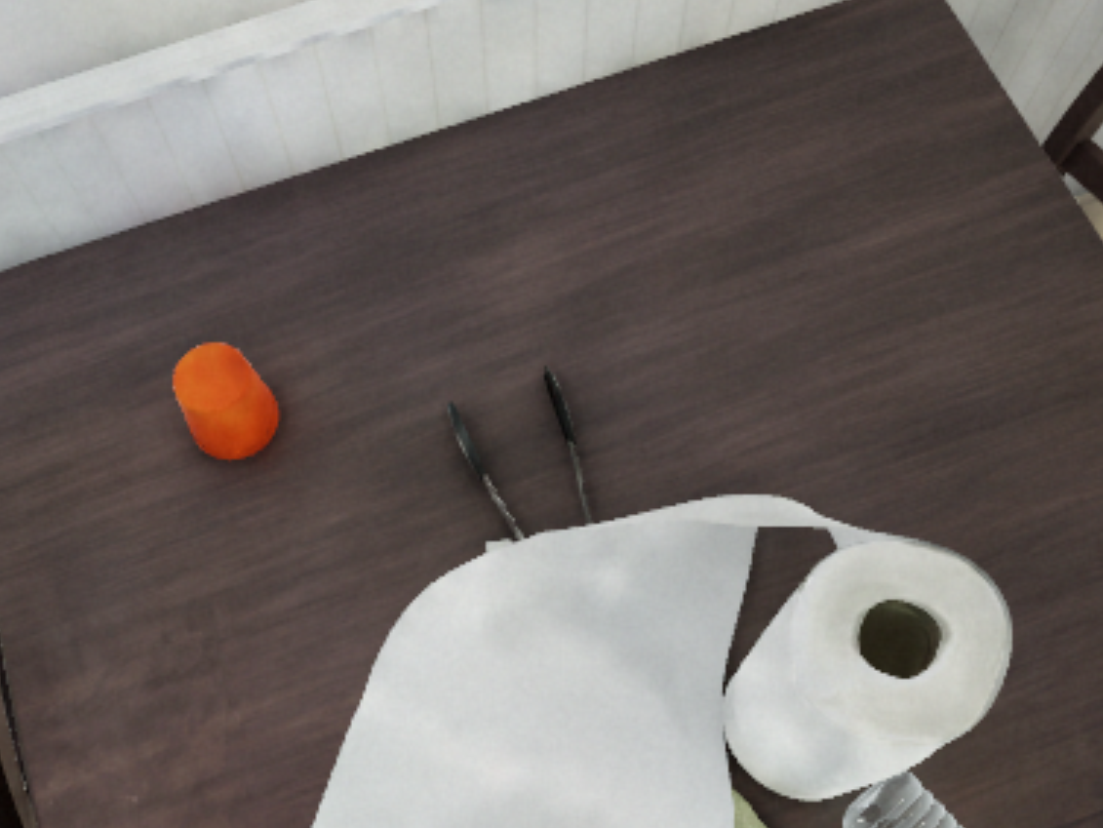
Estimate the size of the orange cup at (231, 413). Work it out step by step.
Actual span ≈ 10.5 cm
Edge pixels: (190, 351), (257, 452)
Apparent span = √((257 − 190)² + (452 − 351)²) = 121 px
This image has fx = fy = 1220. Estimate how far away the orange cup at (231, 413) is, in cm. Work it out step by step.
Depth = focal length × actual span / apparent span = 1220 × 10.5 / 121 = 105.9 cm
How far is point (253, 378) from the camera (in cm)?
97.8
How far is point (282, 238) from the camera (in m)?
1.109
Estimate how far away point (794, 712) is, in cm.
68.5
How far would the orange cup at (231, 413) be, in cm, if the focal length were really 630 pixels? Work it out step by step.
Depth = focal length × actual span / apparent span = 630 × 10.5 / 121 = 54.7 cm
